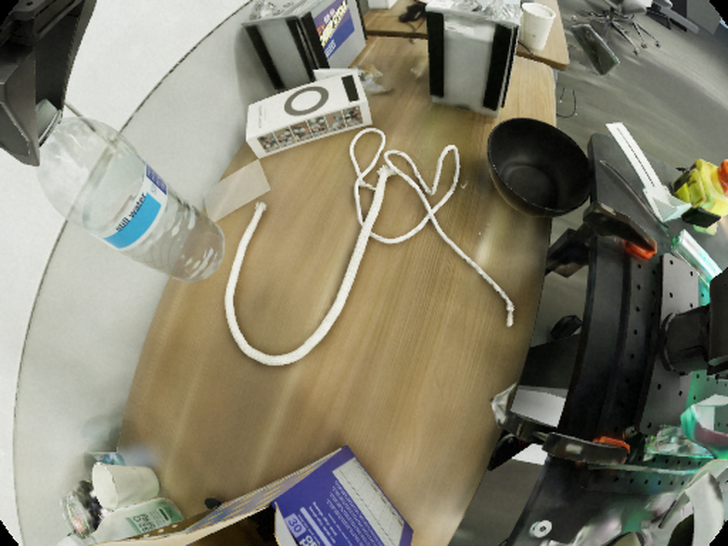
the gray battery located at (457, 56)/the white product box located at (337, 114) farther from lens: The white product box.
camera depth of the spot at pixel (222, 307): 452 millimetres.
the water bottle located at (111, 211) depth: 125 millimetres.
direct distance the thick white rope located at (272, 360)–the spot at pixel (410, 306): 204 millimetres.
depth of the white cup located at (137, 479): 322 millimetres.
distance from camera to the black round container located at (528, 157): 429 millimetres.
